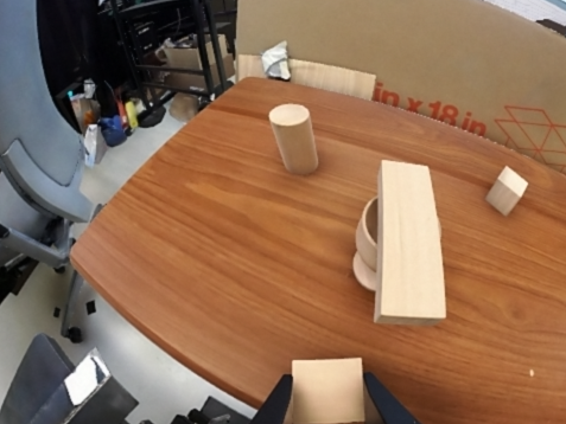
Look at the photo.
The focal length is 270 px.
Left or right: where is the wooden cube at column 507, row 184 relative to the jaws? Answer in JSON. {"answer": "right"}
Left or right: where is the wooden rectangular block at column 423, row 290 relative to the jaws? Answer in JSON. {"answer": "right"}
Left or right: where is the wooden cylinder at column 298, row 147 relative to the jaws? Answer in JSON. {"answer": "left"}
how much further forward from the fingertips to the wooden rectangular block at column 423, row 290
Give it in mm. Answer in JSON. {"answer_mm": 13}
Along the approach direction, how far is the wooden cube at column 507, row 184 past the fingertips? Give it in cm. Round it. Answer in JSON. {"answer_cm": 12}
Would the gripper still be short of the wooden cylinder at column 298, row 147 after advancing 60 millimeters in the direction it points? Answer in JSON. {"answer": true}
